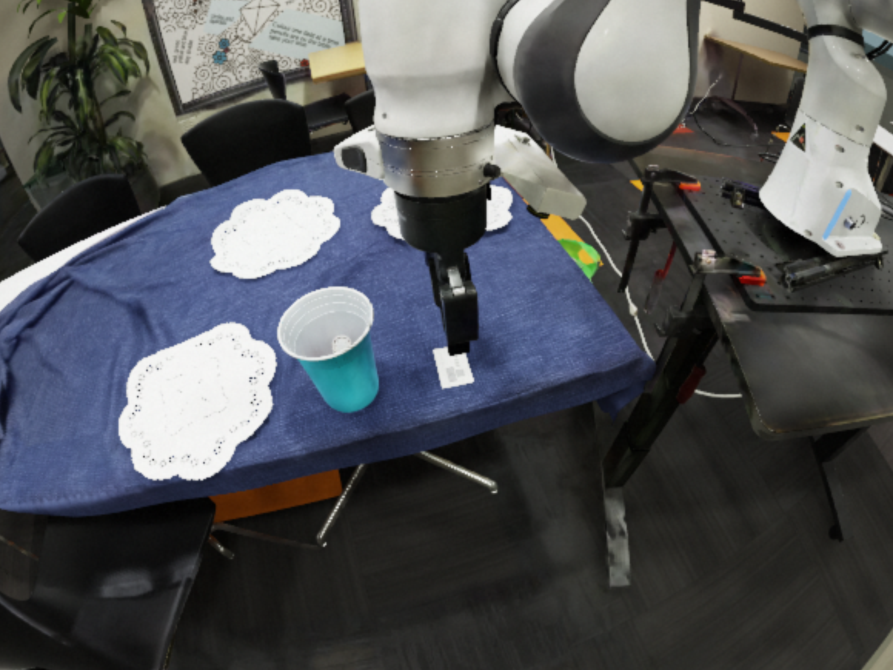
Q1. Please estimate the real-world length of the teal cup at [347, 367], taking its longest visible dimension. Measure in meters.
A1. 0.133m

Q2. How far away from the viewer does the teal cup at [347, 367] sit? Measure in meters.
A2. 0.401m

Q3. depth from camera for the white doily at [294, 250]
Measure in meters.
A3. 0.684m

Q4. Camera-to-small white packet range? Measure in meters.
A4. 0.493m

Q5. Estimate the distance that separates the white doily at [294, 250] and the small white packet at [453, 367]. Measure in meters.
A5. 0.370m

